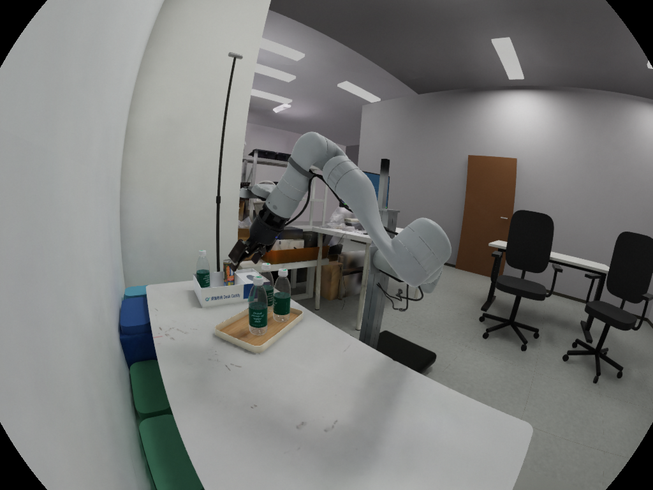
From the lens, the wooden tray @ column 243, row 338 is about 73.0 centimetres away.
From the lens, the spot at column 65, row 344 is about 20.6 centimetres away.
From the lens, the spot at column 521, row 362 is about 136.3 centimetres away.
From the lens, the spot at column 139, row 254 is about 125.2 centimetres away.
From the lens, the clear water bottle @ column 282, row 281 is about 84.4 centimetres away.
From the lens, the spot at column 388, row 311 is about 229.2 centimetres away.
The camera sees the spot at column 120, row 371 at a depth of 56.2 centimetres.
